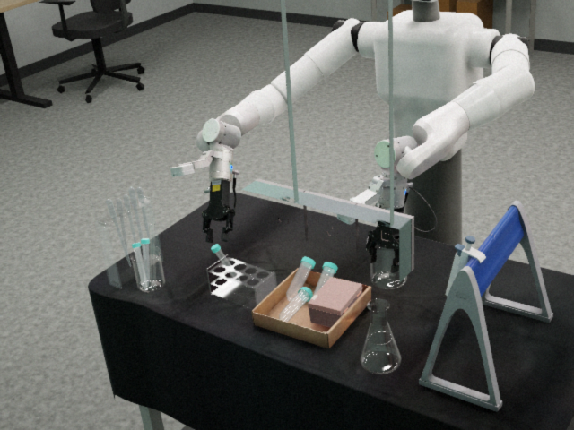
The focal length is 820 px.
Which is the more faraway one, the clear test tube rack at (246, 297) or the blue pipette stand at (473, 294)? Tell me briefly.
The clear test tube rack.
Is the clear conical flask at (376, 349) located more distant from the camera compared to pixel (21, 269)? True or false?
False.
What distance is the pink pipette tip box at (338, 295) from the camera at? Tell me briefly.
I'd estimate 6.1 ft.
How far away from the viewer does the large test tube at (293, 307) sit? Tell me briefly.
Roughly 6.1 ft from the viewpoint.
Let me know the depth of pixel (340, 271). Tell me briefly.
Estimated at 6.7 ft.
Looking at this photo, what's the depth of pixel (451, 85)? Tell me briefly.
It's roughly 6.9 ft from the lens.
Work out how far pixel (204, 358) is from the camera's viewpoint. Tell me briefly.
It's 6.3 ft away.
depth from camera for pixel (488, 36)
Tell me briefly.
It's roughly 6.8 ft from the lens.
